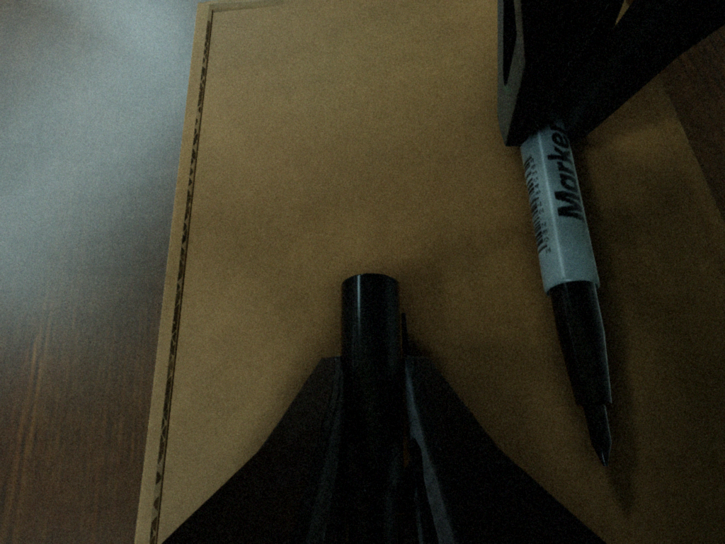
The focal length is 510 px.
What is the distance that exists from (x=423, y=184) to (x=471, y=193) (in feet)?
0.040

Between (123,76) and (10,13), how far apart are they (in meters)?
0.099

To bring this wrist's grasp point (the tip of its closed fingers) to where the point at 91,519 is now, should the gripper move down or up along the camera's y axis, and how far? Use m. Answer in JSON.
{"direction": "down", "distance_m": 0.069}

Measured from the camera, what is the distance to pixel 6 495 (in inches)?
7.64

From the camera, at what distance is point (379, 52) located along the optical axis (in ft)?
0.503

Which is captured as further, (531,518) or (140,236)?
(140,236)

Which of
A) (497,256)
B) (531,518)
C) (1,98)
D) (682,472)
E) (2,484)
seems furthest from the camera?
(1,98)

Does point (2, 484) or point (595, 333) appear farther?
point (2, 484)

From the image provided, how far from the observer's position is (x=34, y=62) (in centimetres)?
29.7

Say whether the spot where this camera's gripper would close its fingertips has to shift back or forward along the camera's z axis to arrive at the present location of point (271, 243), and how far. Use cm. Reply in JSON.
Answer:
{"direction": "forward", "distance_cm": 2.3}

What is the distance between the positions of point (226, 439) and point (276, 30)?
122mm

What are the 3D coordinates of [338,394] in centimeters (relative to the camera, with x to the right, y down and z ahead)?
(-0.4, 2.0, 8.2)

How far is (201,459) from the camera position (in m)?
0.104

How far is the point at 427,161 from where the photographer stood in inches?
5.31

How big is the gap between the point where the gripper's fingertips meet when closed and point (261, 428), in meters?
0.026

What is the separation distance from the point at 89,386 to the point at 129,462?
0.038 meters

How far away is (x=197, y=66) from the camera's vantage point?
0.505 feet

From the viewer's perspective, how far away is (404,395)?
0.098 meters

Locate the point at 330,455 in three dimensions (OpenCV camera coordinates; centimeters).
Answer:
(-0.4, 2.5, 6.9)

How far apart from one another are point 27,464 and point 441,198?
19.1cm

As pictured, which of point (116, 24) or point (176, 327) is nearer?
point (176, 327)

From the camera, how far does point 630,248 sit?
0.400 feet

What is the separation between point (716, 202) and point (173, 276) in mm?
254

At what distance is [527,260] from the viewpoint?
0.398ft

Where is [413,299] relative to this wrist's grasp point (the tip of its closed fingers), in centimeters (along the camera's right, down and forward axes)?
(0.9, -1.6, 1.5)

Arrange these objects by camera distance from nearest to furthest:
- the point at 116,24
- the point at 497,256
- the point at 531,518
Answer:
1. the point at 531,518
2. the point at 497,256
3. the point at 116,24

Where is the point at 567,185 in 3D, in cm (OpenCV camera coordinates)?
(4.6, -1.9, 11.4)
